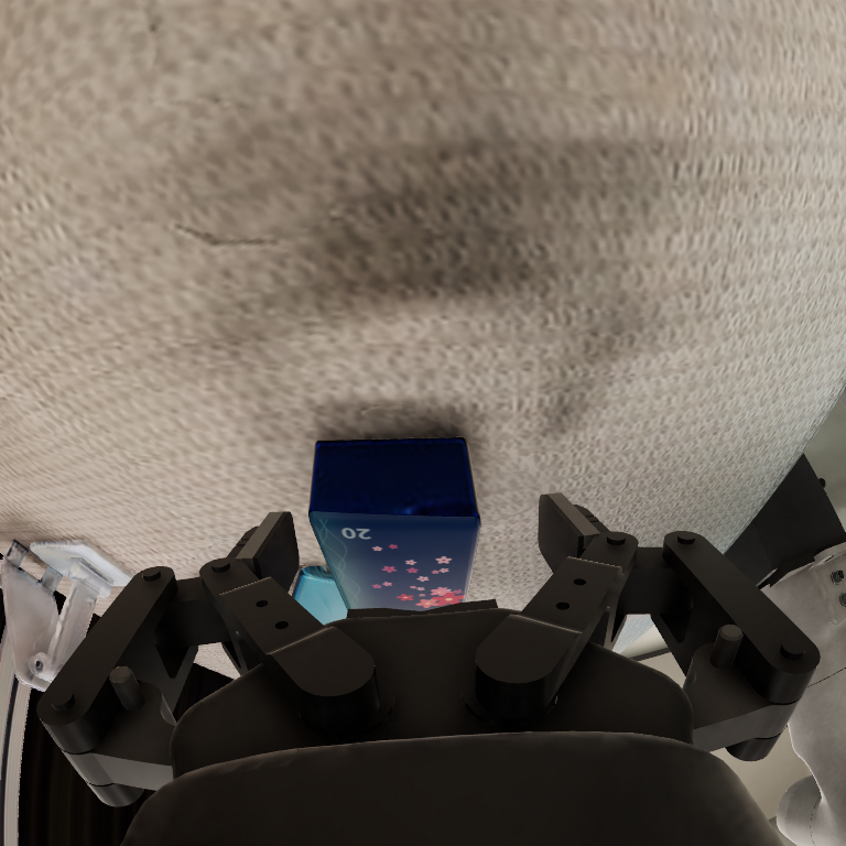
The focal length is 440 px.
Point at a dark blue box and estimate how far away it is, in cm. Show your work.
Pixel: (420, 537)
Edges: (311, 526), (481, 523)
Size in the image = sqrt((481 - 311)^2 + (526 - 523)^2) = 170 px
True size: about 5.3 cm
Distance from the camera = focal length * true size / size in the image = 440 * 5.3 / 170 = 13.7 cm
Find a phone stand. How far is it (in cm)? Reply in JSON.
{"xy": [31, 609], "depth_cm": 20.5}
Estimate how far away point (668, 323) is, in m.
0.120
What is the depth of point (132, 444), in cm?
14.9
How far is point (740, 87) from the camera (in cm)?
6.5
